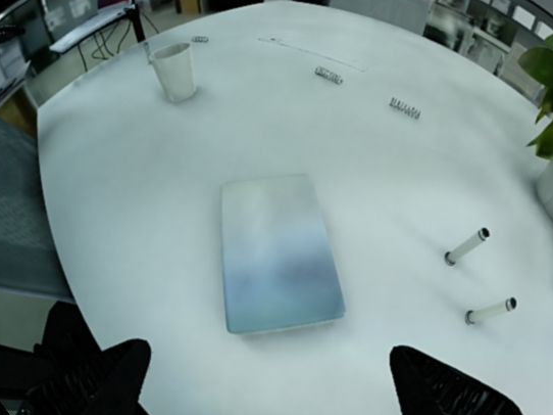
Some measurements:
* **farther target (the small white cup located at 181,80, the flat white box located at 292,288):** the small white cup
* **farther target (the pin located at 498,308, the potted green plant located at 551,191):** the potted green plant
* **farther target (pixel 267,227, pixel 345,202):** pixel 345,202
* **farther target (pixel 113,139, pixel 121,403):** pixel 113,139
